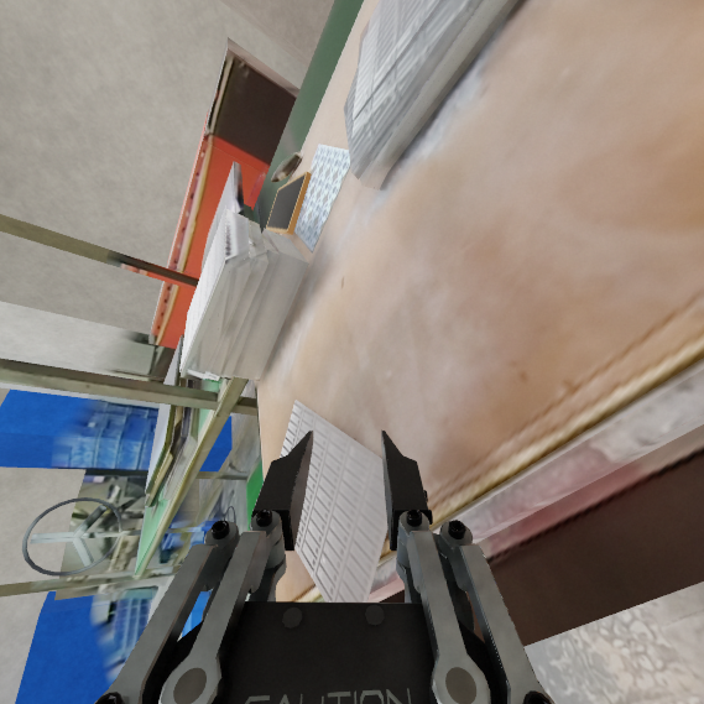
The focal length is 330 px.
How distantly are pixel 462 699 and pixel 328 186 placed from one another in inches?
18.73

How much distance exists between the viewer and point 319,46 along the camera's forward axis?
886 mm

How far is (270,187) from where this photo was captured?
100.6 centimetres

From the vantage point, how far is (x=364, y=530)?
228 millimetres

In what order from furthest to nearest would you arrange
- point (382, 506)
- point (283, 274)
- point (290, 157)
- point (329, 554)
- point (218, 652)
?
1. point (290, 157)
2. point (283, 274)
3. point (329, 554)
4. point (382, 506)
5. point (218, 652)

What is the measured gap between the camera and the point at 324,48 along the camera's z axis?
840mm

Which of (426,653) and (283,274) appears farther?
(283,274)

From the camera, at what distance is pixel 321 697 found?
0.06m

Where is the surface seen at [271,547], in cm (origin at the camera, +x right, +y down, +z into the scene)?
(-2.5, 6.2, 10.3)

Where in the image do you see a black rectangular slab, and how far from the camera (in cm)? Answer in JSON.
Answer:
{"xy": [285, 215], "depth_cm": 54.3}

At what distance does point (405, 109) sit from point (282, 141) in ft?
2.86

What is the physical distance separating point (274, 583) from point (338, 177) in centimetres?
42.7

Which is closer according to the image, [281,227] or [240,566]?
[240,566]

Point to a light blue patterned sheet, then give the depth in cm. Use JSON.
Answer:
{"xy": [314, 204], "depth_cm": 46.9}

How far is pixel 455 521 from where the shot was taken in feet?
0.33

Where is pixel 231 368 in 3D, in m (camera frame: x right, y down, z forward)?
(-0.168, 0.024, 0.470)

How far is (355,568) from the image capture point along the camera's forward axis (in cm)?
22.6

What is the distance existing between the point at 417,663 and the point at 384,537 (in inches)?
5.92

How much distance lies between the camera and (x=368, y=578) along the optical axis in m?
0.21
